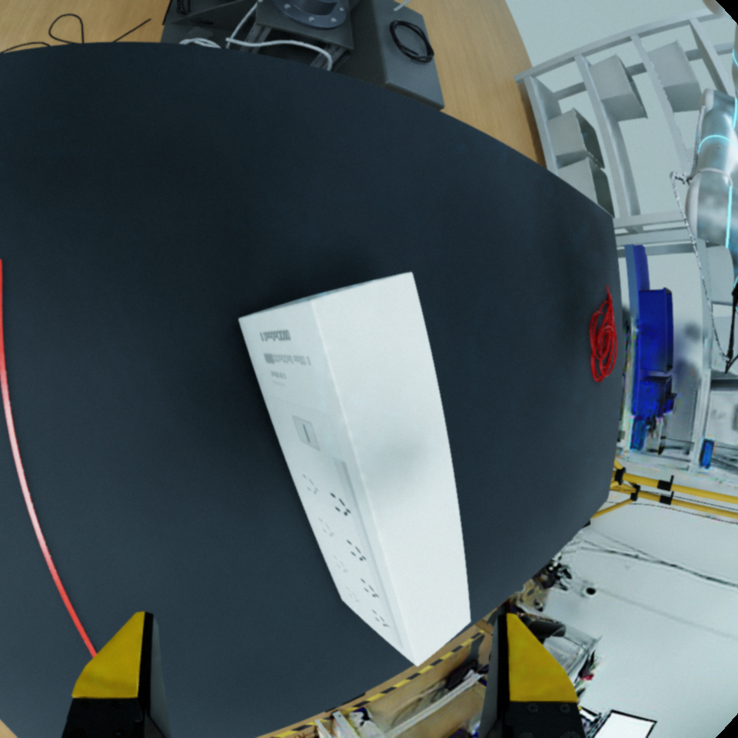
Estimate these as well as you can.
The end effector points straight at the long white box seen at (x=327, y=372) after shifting zero centimetres right and eight centimetres up.
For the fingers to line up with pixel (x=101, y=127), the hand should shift sixteen centimetres left.
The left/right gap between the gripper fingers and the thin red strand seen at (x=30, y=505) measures twenty centimetres left.
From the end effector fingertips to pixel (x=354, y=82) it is forty-one centimetres.
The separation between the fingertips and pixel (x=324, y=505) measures thirteen centimetres.
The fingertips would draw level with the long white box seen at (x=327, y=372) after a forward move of seven centimetres.
